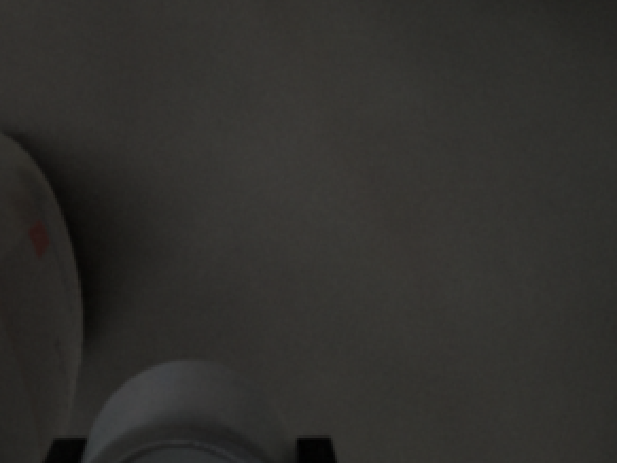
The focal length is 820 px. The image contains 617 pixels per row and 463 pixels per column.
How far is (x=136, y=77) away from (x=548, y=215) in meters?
0.251

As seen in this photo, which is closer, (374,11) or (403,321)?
(374,11)

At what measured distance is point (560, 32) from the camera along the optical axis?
46.5 cm

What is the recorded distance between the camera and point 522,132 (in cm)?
47.7

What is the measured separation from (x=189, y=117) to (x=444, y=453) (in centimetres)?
26.0

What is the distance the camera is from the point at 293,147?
0.456m

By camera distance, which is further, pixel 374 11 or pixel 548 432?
pixel 548 432

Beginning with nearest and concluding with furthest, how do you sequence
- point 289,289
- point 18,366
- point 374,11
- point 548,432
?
point 18,366
point 374,11
point 289,289
point 548,432

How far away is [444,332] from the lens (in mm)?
502

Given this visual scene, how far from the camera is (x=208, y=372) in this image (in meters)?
0.163

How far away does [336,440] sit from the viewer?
1.669 feet

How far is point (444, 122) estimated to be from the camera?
18.40 inches

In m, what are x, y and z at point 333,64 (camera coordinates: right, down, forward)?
(0.014, -0.092, 0.448)

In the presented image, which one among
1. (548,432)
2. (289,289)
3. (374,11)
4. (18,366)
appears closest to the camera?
(18,366)

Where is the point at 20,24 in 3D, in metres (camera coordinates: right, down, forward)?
(-0.152, -0.109, 0.413)

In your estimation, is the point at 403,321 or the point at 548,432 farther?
the point at 548,432

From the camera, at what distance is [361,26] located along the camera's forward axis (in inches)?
17.52

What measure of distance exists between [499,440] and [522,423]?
1.8 cm

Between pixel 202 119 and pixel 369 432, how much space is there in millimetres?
216

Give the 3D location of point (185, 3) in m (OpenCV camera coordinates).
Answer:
(-0.065, -0.122, 0.425)

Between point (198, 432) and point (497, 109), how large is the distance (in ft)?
1.202

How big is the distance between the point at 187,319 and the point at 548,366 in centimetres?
22.2

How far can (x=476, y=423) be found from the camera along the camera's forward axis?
1.711ft
